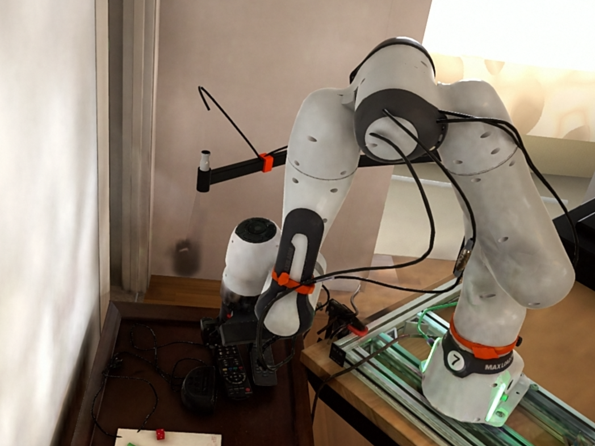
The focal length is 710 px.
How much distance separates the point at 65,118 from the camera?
1.108 m

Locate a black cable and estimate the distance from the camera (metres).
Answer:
[116,361], 1.393 metres

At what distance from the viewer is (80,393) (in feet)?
4.794

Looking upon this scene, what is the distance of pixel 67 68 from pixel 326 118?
420mm

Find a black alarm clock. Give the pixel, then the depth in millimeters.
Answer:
[197, 387], 1335 millimeters

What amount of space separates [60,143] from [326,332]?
27.91 inches

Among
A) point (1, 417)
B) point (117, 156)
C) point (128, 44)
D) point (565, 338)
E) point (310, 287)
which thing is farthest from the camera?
point (117, 156)

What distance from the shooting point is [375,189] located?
2.635 meters

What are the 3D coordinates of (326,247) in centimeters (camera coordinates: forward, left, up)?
(275.9, -11.3, -9.4)

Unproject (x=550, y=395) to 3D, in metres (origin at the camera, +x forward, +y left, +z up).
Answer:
(1.371, -0.486, -0.331)

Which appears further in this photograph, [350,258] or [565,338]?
[350,258]

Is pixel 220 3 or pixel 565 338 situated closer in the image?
pixel 565 338

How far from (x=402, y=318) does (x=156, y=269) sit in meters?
1.480

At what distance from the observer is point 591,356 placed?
61.13 inches

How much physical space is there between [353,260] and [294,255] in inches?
67.54

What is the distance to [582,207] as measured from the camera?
1957 millimetres

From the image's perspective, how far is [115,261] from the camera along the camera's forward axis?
2.625 metres

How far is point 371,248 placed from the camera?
2.769 metres

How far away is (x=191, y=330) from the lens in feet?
5.027
